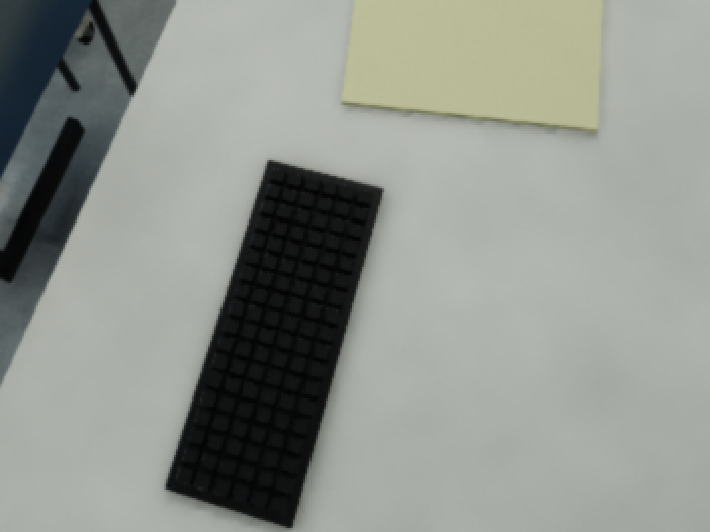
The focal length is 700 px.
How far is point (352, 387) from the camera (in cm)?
71.3
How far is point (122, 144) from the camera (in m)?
0.793
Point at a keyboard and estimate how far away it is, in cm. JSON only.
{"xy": [308, 288], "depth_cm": 72.2}
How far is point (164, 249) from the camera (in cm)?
76.0
